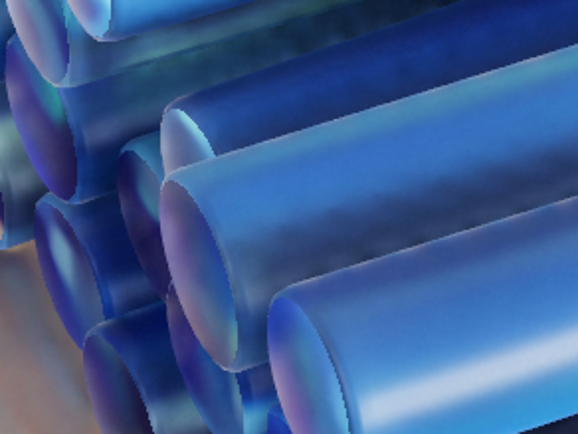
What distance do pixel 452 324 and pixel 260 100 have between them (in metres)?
0.058

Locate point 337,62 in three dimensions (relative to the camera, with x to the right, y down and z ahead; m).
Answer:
(0.006, -0.018, 0.470)

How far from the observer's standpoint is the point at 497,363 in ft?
1.376

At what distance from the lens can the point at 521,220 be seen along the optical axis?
0.430 m

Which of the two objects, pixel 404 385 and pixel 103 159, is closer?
pixel 404 385

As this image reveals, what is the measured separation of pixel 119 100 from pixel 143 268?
0.075 ft

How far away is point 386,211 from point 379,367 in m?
0.025

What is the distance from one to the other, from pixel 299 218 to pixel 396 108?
21mm

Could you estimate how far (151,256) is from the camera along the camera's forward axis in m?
0.498

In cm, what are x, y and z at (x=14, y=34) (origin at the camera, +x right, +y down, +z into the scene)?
(-3.5, -2.3, 50.3)

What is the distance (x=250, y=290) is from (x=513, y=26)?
0.209 feet

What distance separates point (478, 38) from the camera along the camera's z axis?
0.474m

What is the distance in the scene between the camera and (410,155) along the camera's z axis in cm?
43.7

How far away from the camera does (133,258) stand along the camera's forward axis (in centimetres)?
50.4

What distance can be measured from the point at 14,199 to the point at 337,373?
0.110 metres

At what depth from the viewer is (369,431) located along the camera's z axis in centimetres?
41.5

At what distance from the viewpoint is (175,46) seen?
486 mm

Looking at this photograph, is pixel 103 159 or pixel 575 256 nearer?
pixel 575 256

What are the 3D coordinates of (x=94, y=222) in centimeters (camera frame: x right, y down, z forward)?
(-2.5, 0.1, 50.4)

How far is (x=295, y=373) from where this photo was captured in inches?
16.79
